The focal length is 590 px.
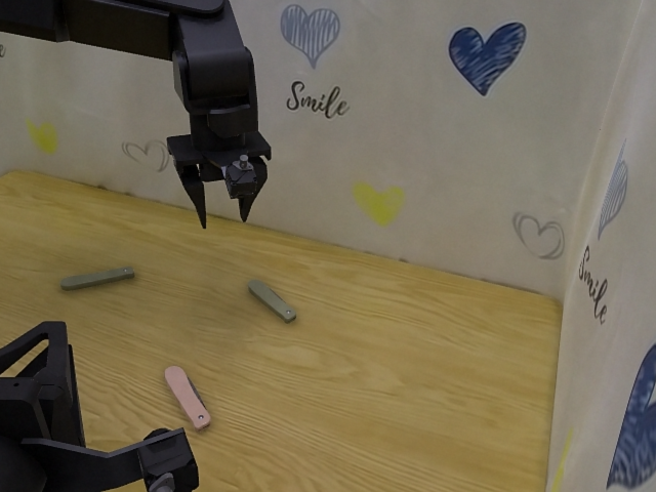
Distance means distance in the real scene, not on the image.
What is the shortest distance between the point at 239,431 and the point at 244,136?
31.9 cm

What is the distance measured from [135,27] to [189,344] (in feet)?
1.252

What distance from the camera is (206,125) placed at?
596 millimetres

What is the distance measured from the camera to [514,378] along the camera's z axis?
2.371 feet

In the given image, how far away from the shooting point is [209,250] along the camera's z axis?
925 millimetres

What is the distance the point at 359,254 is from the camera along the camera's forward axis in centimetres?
93.3

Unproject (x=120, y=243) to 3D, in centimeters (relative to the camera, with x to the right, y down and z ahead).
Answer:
(-33.0, -0.4, 93.2)

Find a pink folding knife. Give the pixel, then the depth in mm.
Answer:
(191,397), 663 mm

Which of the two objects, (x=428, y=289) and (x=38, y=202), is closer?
(x=428, y=289)

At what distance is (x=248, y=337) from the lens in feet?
2.505

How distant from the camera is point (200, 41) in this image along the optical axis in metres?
0.566

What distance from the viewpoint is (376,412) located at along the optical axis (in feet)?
2.198

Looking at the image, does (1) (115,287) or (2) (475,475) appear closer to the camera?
(2) (475,475)

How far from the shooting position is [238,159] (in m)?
0.598

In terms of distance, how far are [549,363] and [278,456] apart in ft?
1.197

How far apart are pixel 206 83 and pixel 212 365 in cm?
34.0

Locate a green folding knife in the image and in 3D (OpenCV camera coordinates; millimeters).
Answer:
[259,289], at (-96, 62, 831)

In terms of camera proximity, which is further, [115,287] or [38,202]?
[38,202]

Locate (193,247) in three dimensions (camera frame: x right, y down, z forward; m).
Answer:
(-0.214, 0.002, 0.930)
